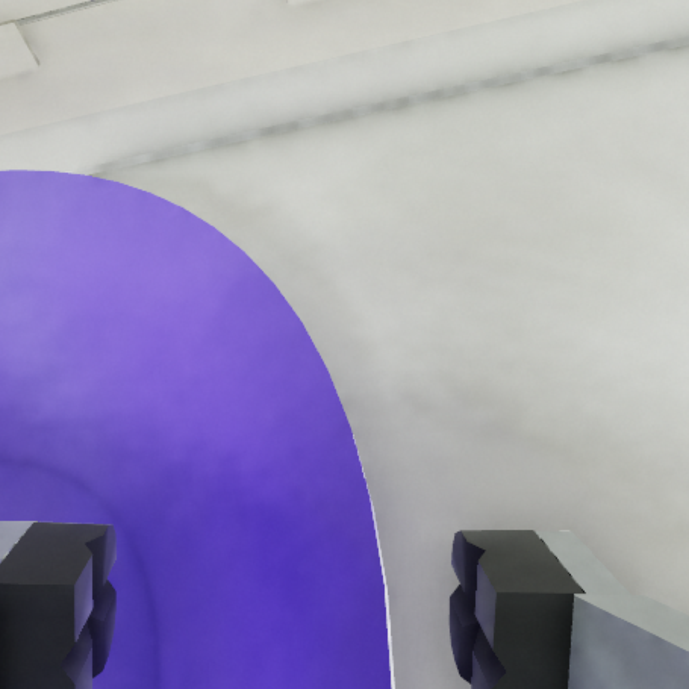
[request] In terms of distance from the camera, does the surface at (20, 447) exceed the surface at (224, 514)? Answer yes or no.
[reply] yes
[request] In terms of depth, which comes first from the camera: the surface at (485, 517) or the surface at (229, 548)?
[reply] Going with the surface at (229, 548).
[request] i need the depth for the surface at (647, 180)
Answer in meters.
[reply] Depth: 0.178 m.
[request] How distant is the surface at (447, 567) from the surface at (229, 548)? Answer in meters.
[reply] That's roughly 0.043 m.
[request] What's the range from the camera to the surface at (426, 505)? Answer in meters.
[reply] The camera is 0.137 m from the surface at (426, 505).
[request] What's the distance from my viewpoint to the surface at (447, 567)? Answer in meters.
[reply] Depth: 0.130 m.
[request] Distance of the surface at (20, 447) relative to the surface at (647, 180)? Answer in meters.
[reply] Roughly 0.172 m in a straight line.
